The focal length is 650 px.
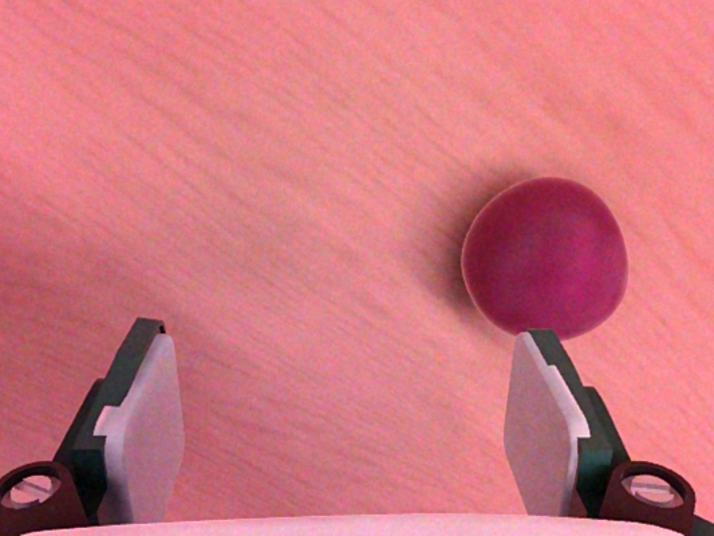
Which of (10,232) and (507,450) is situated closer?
(507,450)

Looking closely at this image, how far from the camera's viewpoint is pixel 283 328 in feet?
0.835

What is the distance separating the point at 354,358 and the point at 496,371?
5.8 centimetres

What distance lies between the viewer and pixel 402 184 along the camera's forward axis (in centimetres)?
23.4

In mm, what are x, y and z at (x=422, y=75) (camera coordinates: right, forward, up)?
(22, 220, 64)

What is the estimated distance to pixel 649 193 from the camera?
239 mm

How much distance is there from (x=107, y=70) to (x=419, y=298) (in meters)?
0.137

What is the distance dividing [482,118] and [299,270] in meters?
0.085

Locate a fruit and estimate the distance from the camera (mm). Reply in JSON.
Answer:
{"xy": [553, 227], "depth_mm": 195}

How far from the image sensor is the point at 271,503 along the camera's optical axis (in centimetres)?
28.8

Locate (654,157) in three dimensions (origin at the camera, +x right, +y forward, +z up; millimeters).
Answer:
(105, 234, 39)

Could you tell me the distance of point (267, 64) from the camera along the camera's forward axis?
21.6 cm

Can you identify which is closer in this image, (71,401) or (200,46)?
(200,46)

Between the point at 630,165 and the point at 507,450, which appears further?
the point at 630,165

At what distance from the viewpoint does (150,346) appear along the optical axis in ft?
0.437

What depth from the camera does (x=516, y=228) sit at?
19.9 cm

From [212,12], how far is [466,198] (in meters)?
0.107

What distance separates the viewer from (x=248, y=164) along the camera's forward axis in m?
0.229
